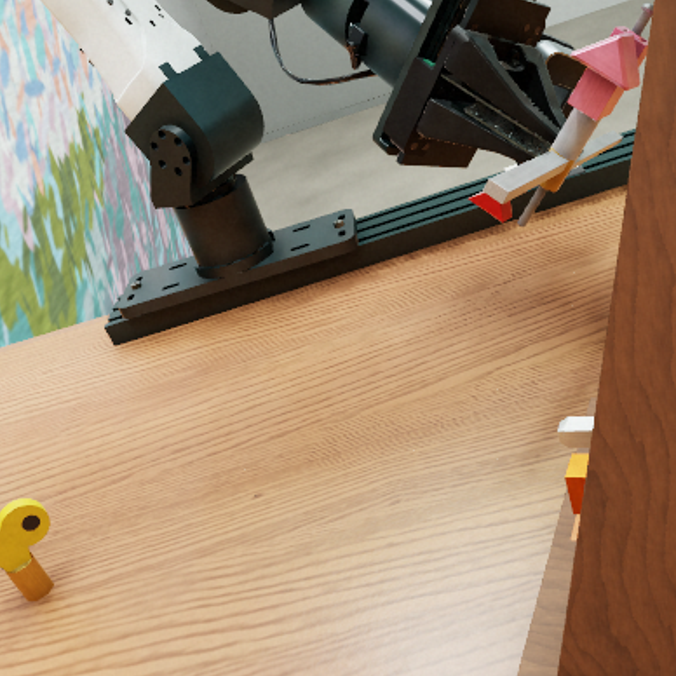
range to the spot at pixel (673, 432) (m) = 0.217
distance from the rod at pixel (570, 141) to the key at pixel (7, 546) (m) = 0.342
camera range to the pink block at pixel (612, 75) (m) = 0.353
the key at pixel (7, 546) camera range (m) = 0.430
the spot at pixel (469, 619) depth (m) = 0.336
